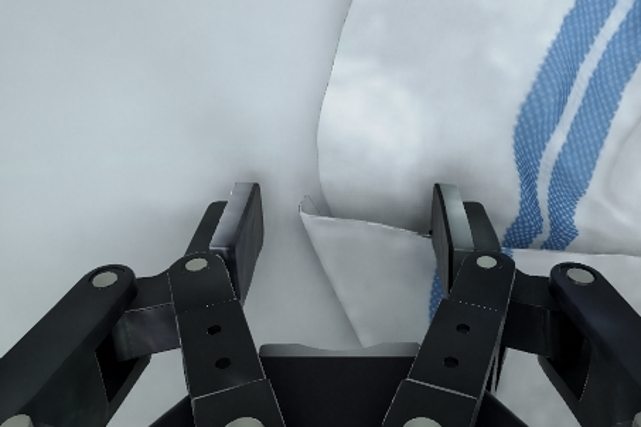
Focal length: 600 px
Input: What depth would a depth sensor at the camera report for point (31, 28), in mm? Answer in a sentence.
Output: Point (31, 28) sits about 172 mm away.
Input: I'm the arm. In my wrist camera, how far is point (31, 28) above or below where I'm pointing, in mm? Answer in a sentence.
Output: Jog 51 mm up.
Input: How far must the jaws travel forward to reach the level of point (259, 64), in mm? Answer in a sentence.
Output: That'd be 10 mm.
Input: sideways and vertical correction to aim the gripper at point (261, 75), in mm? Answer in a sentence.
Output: You'd go 26 mm left and 37 mm up.
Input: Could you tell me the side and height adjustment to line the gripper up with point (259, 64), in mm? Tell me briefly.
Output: Roughly 26 mm left and 40 mm up.
